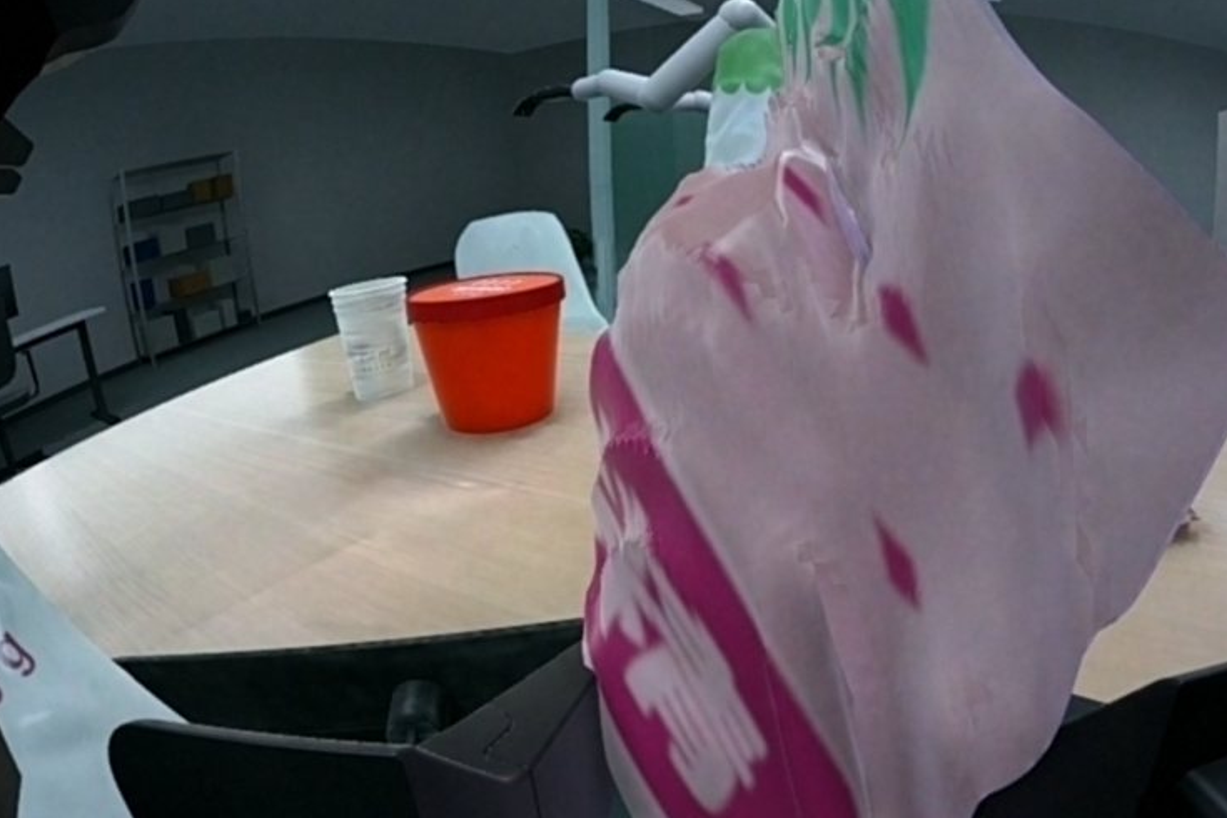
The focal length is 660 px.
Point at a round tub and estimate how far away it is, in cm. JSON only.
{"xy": [473, 379], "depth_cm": 43.1}
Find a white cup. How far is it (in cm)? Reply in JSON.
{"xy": [379, 302], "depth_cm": 50.9}
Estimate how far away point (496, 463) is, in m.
0.41
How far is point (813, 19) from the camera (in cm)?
7.1
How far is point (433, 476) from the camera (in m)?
0.40
